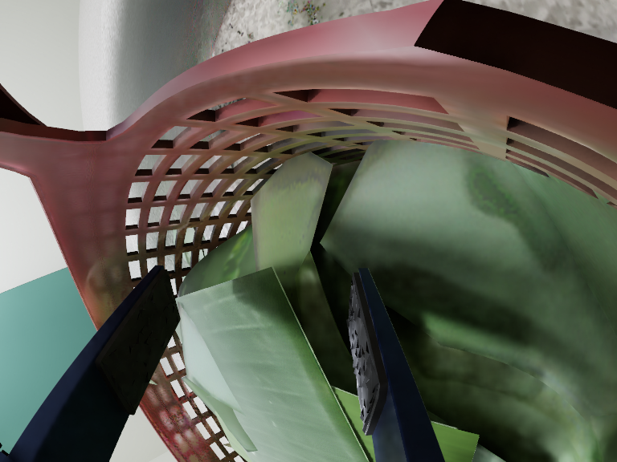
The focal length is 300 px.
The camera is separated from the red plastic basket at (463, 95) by 21 millimeters.
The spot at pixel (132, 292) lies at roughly 88 millimeters from the camera.
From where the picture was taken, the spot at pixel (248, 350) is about 135 millimeters away.
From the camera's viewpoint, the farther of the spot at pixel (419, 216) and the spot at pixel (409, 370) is the spot at pixel (419, 216).
